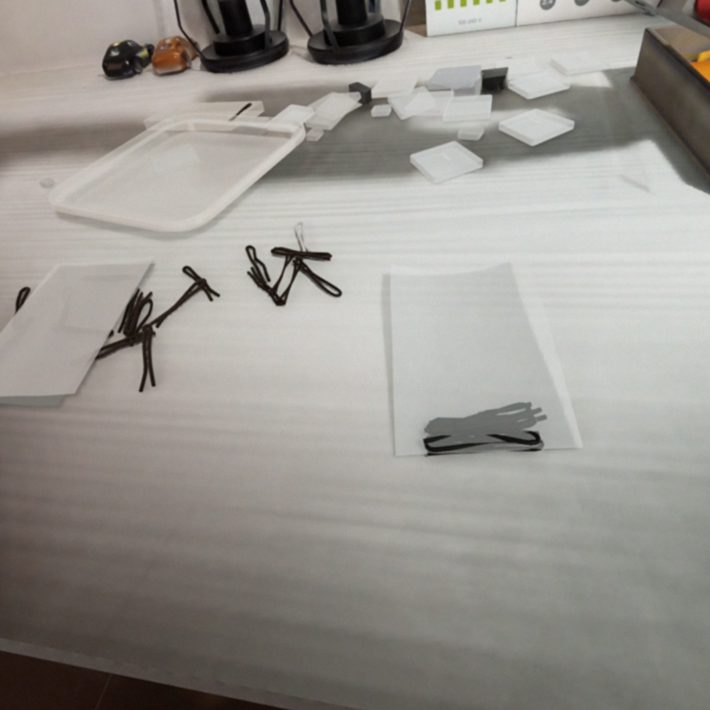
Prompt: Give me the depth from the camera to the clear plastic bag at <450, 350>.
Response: about 196mm

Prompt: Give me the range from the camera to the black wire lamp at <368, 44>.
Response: about 460mm

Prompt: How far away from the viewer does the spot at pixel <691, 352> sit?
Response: about 182mm

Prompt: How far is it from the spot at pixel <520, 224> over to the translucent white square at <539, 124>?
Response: about 108mm

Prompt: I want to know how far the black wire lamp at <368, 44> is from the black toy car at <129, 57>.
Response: about 282mm

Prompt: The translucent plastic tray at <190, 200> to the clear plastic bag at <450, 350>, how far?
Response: about 217mm

